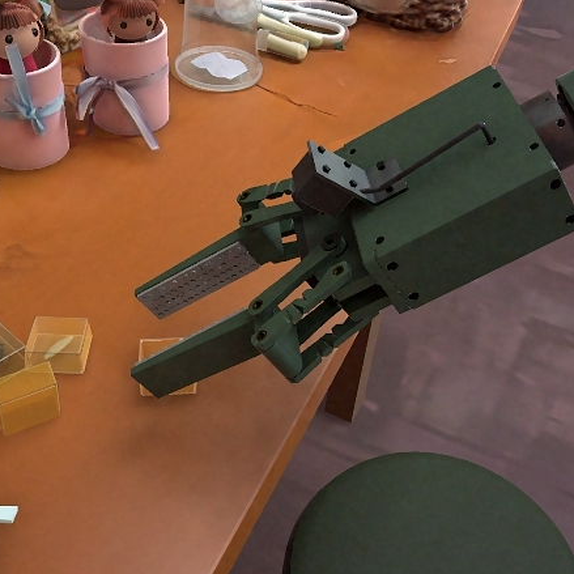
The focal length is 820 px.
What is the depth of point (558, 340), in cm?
158.7
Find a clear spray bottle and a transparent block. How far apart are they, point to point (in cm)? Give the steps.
Clear spray bottle: at (213, 39), depth ≈ 68.9 cm
Transparent block: at (69, 344), depth ≈ 44.9 cm
Offset across the image ≈ 23.0 cm
Depth offset = 68.9 − 44.9 = 24.0 cm
Straight-line distance = √(offset across the image² + depth offset²) = √(23.0² + 24.0²) = 33.2 cm
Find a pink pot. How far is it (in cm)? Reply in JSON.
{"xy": [11, 94], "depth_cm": 55.3}
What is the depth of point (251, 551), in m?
1.176
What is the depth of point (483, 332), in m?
1.581
